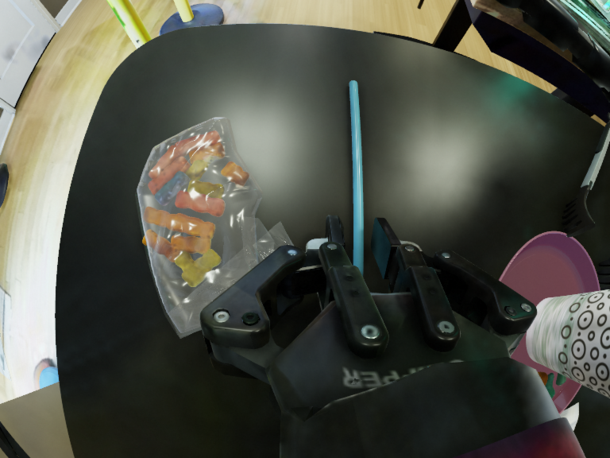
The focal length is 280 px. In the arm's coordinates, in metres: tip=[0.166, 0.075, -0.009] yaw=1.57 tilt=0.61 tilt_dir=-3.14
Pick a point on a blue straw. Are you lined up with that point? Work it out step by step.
Blue straw: at (357, 156)
Where the gripper would land if it went straight down: (350, 233)
Offset right in the picture ≈ 0.004 m
Offset up in the picture ≈ 0.054 m
Picture right, in the arm's axes = (cos(yaw), sin(yaw)) = (cos(1.57), sin(1.57)) = (0.001, 1.000)
Picture up, in the arm's axes = (-sin(yaw), cos(yaw)) = (-1.000, 0.001)
Move = offset right × picture right + offset up × picture up = 0.004 × (0.001, 1.000) + 0.054 × (-1.000, 0.001) = (-0.054, 0.004) m
New position = tip + move = (0.166, 0.075) + (-0.054, 0.004) = (0.112, 0.079) m
Distance to move = √((-0.054)² + 0.004²) = 0.054 m
Lined up (within 0.02 m)? 0.054 ≥ 0.02, so no
